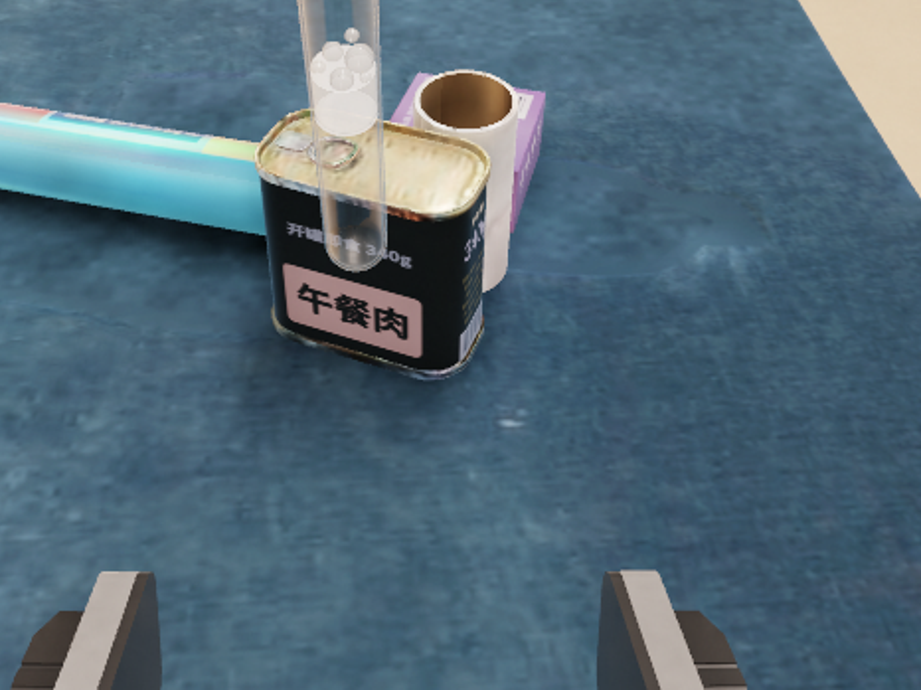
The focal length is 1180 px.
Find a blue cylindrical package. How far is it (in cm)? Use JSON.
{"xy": [226, 196], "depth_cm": 56.4}
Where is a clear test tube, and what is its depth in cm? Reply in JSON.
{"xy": [340, 10], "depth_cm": 29.2}
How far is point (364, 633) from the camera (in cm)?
41.8
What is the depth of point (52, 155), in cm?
58.6
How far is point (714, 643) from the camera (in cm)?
15.0
